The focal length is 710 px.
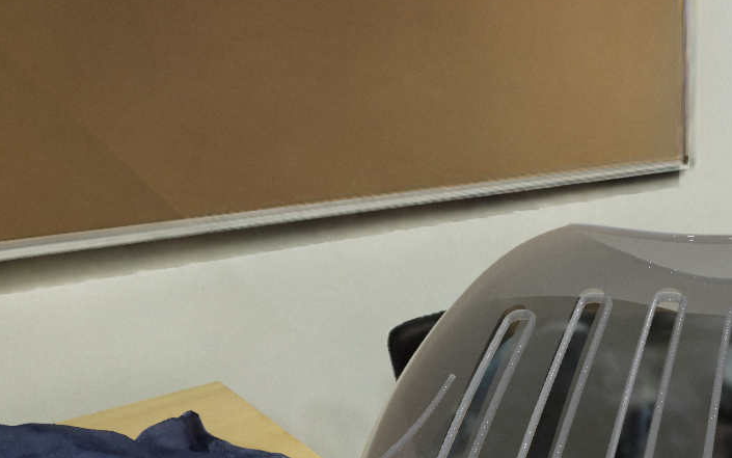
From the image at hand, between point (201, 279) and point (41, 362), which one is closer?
point (41, 362)

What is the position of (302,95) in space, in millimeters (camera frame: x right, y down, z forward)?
(-79, -168, 891)

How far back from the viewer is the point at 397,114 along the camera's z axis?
972 mm

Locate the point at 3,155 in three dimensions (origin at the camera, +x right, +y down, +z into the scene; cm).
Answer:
(-36.2, -7.4, 72.0)

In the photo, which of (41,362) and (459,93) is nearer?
(41,362)

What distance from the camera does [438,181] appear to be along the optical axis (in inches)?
40.33

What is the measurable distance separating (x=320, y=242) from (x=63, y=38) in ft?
1.27

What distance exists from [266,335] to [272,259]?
0.326 ft

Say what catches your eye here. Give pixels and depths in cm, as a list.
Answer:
- translucent plastic cover [552, 273]: 14.9 cm

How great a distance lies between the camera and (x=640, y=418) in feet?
0.73

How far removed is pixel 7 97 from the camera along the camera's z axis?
71.6 cm

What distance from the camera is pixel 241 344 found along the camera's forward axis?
2.944 ft

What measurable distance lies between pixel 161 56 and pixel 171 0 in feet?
0.21

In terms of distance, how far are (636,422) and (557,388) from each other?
2.9 cm

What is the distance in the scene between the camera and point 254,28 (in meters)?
0.85

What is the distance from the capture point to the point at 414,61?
0.98 meters

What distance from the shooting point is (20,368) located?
0.76m

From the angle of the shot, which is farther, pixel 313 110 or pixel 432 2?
pixel 432 2
